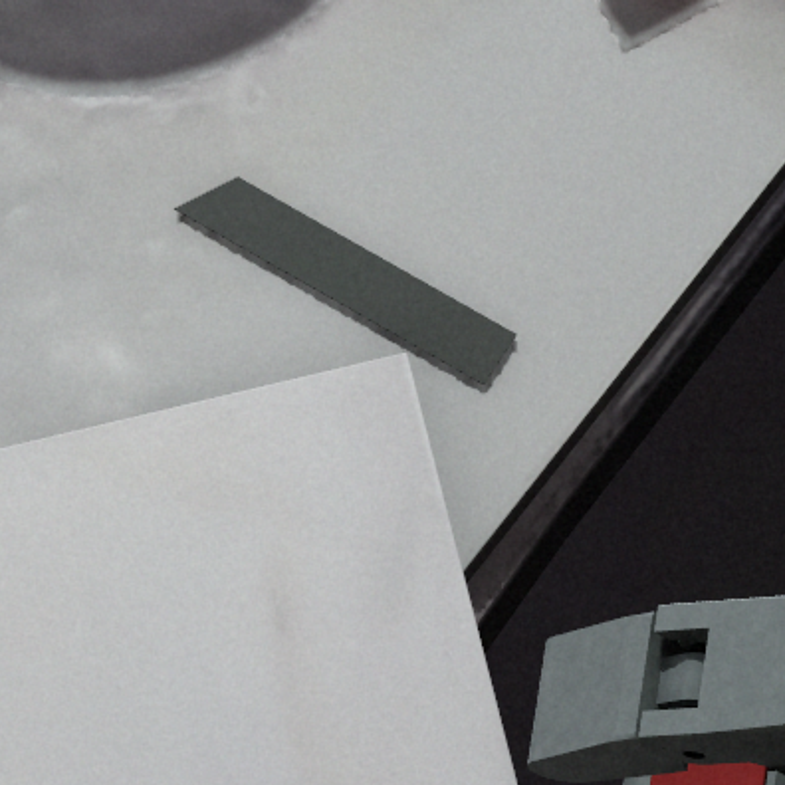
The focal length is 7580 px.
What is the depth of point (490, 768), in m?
1.98
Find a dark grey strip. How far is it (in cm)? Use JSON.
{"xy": [441, 339], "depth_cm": 206.0}
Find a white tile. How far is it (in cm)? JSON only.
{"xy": [209, 627], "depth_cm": 200.1}
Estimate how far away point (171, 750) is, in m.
1.99
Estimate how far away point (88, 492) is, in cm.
201.5
